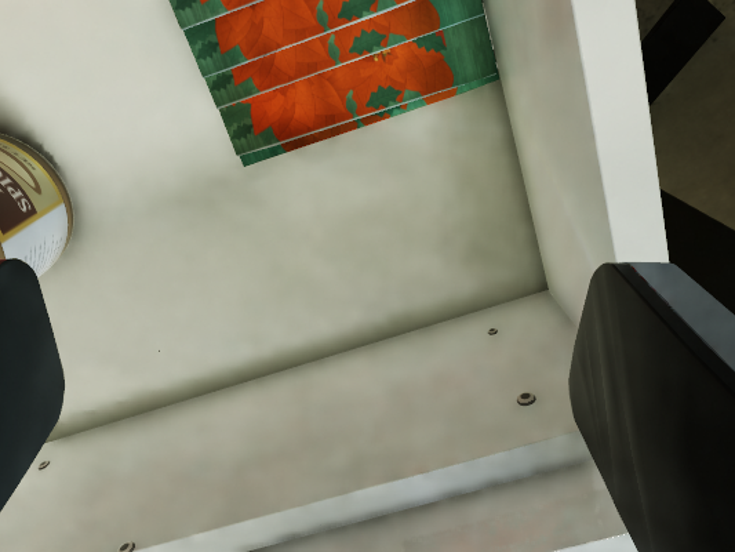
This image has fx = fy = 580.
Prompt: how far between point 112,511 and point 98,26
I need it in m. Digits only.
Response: 0.217

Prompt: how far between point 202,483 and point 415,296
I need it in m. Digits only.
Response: 0.139

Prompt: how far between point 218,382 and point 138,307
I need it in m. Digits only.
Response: 0.062

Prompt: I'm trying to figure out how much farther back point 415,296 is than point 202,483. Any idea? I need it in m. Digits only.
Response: 0.050

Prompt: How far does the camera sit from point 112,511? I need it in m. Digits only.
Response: 0.263

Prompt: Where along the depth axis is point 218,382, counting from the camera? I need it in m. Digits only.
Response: 0.328

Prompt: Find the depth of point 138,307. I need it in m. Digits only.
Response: 0.307

